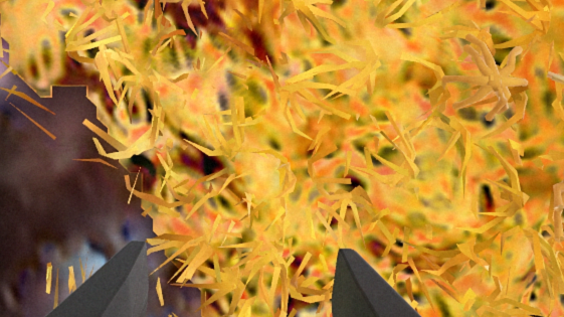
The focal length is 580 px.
the tan-yellow floret located at x=489, y=80 lateral offset from jaws = Right: 6.0cm
the tan-yellow floret located at x=489, y=80 distance along gripper axis = 4.3cm
end effector approach offset of the point at x=504, y=203 = 4.8cm
